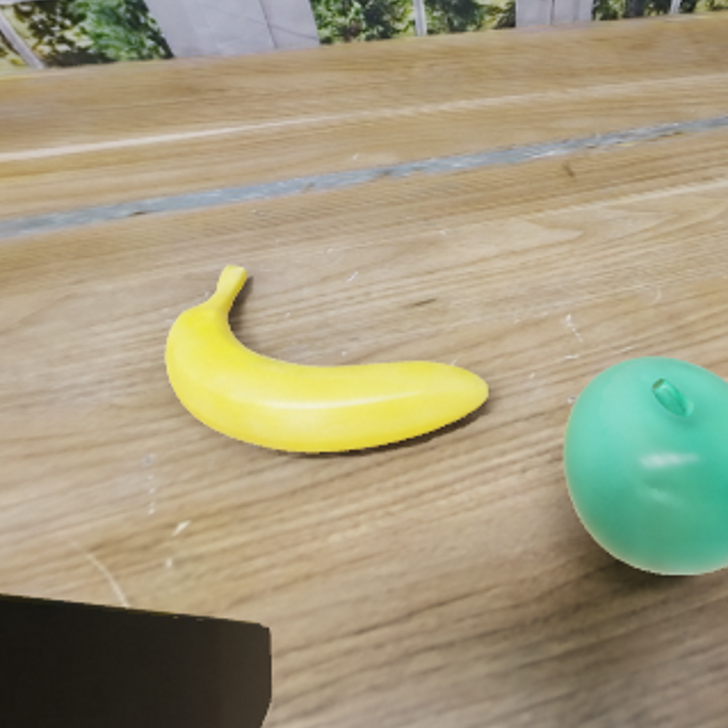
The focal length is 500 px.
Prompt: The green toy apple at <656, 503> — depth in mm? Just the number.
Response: 144

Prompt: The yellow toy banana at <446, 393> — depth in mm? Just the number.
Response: 226

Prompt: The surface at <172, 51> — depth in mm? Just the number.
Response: 531

